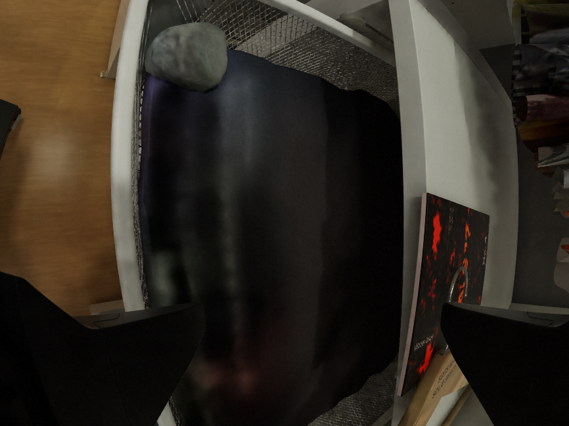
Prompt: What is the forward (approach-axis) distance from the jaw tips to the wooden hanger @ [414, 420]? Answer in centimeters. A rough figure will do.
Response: 7 cm in the pointing direction.

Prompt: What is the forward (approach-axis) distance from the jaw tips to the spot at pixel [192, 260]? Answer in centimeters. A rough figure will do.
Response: 9 cm in the pointing direction.

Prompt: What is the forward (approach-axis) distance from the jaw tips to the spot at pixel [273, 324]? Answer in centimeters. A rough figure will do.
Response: 14 cm in the pointing direction.

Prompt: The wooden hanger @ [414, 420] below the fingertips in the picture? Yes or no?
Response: Yes.

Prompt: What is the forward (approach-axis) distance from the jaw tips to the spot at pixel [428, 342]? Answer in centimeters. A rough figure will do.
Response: 10 cm in the pointing direction.

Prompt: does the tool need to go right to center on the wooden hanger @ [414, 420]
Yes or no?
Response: yes

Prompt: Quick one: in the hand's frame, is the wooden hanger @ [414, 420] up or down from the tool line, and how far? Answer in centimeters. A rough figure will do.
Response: Move 12 cm down.

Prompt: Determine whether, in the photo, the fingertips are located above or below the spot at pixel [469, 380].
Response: The fingertips appear above the spot at pixel [469, 380] in the photo.

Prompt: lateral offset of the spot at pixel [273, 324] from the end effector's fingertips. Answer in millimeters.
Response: Estimate: 40 mm to the left.

